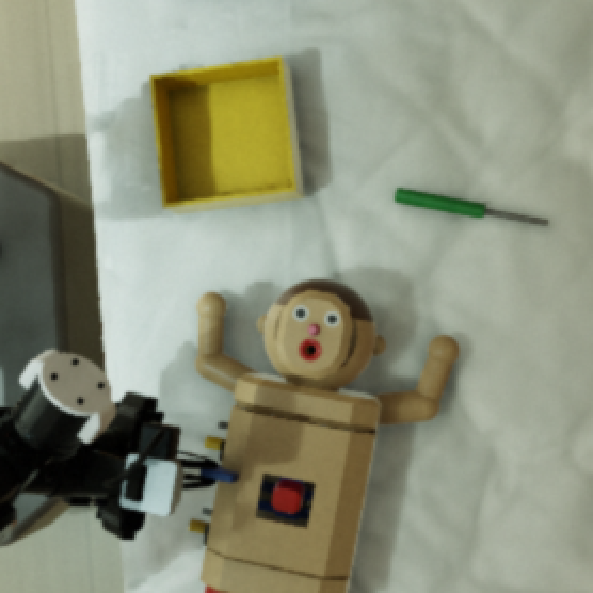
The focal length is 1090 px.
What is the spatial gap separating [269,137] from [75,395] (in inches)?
14.57

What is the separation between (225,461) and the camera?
990mm

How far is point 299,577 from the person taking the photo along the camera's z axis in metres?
0.967

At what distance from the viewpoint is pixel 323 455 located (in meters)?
0.966

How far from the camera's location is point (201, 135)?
3.536 ft

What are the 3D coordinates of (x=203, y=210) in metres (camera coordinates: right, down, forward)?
(-0.091, -0.085, 1.072)

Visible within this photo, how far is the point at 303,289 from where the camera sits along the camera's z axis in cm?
98.1

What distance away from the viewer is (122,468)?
0.846 m

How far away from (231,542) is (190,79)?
1.437 feet

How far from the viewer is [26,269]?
4.747 ft

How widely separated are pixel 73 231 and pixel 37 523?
397 millimetres

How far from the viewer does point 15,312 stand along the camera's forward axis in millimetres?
1446

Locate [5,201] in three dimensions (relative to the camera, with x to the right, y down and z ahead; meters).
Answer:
(-0.388, -0.127, 1.454)

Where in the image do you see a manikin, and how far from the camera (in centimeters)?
(267, 591), 97.1 centimeters

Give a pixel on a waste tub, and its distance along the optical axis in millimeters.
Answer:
[246,152], 1071 millimeters
